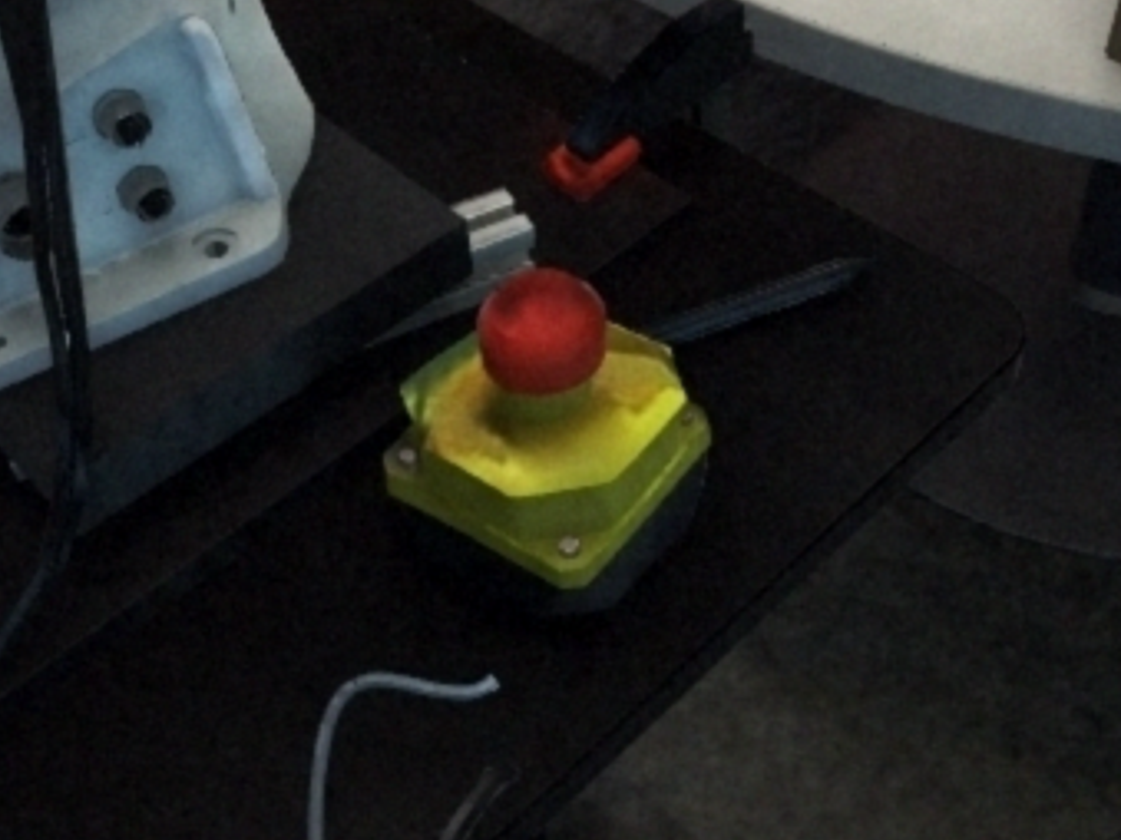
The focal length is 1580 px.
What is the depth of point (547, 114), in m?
0.649
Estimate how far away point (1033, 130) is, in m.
0.726
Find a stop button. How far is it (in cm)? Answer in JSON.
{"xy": [570, 458], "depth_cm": 45.6}
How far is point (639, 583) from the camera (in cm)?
51.4
